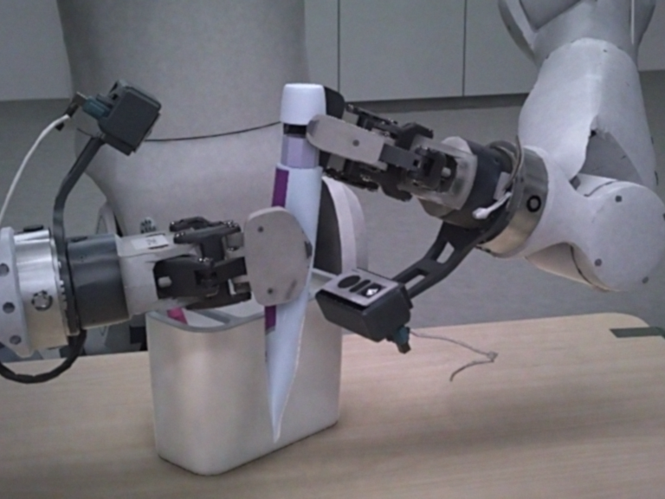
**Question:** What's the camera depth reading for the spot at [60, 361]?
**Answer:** roughly 1.29 m

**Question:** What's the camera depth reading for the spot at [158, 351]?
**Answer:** roughly 1.08 m

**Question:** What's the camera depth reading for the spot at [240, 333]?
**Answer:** roughly 1.06 m

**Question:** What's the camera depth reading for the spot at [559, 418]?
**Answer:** roughly 1.18 m

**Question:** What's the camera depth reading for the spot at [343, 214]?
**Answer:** roughly 1.44 m

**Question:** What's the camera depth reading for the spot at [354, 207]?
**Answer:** roughly 1.45 m

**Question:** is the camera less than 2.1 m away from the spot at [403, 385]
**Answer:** yes

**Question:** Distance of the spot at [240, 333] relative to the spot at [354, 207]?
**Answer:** roughly 0.41 m

